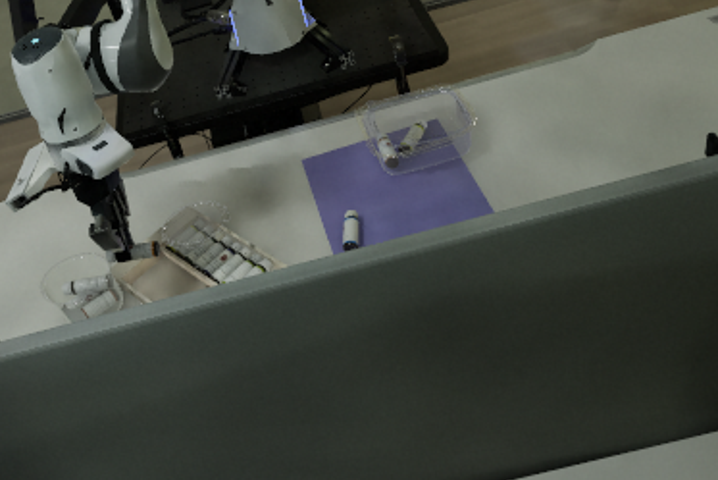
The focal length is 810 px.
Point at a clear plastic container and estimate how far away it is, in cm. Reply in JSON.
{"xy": [409, 122], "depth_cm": 138.2}
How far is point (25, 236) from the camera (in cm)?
151.5
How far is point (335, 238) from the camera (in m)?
1.31
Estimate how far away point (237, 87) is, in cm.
164.8
